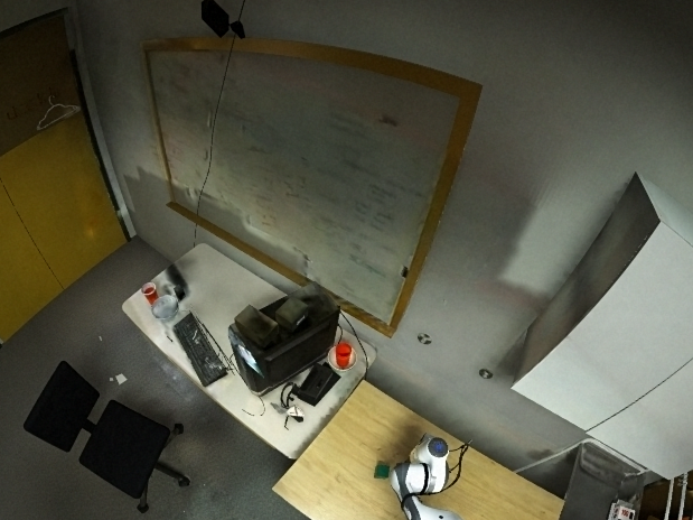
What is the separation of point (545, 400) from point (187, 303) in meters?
1.906

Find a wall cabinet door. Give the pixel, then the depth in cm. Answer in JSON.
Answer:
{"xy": [580, 381], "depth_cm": 81.9}

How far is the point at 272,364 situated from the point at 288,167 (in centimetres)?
86.3

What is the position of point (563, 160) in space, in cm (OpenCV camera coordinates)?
(64.4, -29.7, 81.6)

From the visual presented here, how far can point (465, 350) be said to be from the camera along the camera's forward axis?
1487 millimetres

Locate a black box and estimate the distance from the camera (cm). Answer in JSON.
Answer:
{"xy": [318, 380], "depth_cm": 157.0}

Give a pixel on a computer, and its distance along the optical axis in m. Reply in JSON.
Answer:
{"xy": [305, 341], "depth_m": 1.398}

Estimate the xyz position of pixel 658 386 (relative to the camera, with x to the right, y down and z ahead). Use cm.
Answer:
(94.4, 34.4, 63.4)

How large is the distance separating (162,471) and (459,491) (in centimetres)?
176.7

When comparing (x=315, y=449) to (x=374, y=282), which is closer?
(x=315, y=449)

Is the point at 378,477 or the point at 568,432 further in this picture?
the point at 568,432

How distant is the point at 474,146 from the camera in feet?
3.148

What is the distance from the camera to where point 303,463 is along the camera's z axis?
116.8 centimetres

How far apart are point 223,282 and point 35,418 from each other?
1389 mm

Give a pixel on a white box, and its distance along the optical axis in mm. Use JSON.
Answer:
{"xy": [618, 503], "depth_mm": 989}

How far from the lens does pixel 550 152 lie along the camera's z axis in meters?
0.829

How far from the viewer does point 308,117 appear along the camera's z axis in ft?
3.983

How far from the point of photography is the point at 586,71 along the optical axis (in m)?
0.634

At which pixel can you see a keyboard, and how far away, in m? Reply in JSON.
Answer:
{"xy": [185, 327], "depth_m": 1.702}

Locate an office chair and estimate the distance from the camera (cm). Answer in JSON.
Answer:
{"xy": [112, 440], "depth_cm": 135.7}

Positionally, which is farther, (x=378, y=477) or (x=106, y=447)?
(x=106, y=447)

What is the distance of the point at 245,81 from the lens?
125.0 cm

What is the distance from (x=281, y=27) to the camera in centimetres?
102.4
